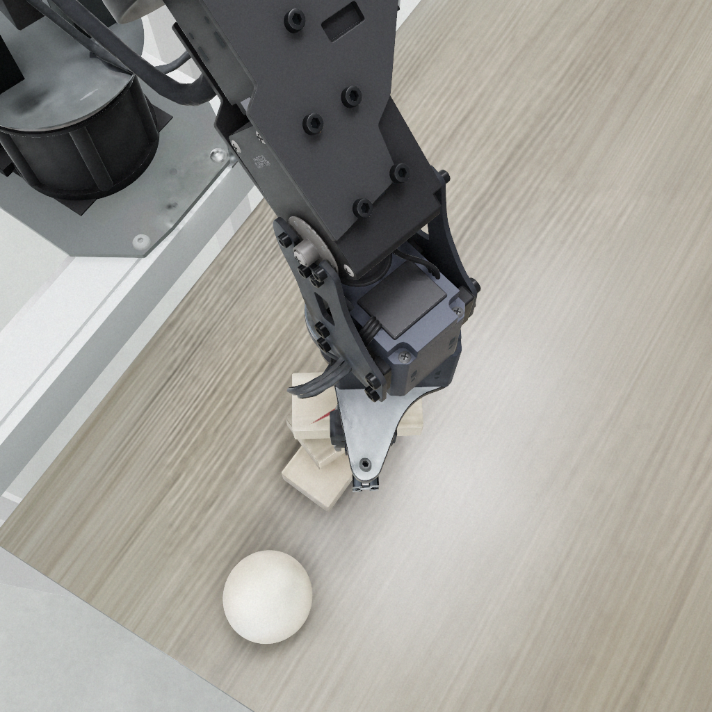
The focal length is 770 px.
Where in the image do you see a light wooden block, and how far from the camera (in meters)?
(323, 491), 0.383 meters

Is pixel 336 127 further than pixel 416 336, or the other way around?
pixel 416 336

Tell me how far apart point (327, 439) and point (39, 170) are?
0.229 m

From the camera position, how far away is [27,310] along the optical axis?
0.484 m

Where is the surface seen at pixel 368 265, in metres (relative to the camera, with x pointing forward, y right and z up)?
(0.201, 0.003, 0.024)

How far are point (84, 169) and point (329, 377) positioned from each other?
260mm

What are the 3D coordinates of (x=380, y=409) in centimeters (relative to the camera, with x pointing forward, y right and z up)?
(30.4, 1.0, -2.1)

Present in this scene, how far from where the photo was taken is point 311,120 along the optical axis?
0.602 feet

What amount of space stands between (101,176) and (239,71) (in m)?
0.283

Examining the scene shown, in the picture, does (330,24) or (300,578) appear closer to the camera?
(330,24)

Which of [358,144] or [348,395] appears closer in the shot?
[358,144]

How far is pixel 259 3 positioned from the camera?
0.177 m

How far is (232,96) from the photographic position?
0.201 metres

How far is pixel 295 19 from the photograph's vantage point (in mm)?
180

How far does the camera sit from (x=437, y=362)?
0.835 feet

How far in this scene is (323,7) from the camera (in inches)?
7.23

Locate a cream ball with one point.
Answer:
[263, 590]

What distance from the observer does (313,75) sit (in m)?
0.185

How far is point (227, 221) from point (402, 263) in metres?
0.812
